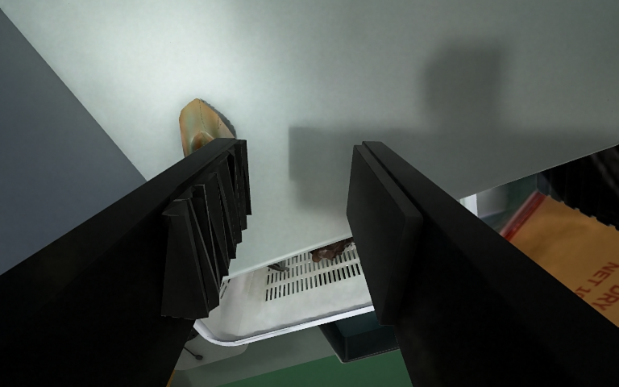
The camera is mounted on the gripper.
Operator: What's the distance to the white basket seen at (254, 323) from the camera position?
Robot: roughly 0.584 metres
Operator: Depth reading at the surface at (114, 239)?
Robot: roughly 0.029 metres
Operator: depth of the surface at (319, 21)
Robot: roughly 0.100 metres
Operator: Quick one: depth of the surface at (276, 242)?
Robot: roughly 0.150 metres
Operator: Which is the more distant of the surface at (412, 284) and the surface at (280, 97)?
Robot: the surface at (280, 97)
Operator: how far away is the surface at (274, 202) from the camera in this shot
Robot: roughly 0.137 metres
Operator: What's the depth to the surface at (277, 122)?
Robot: roughly 0.117 metres
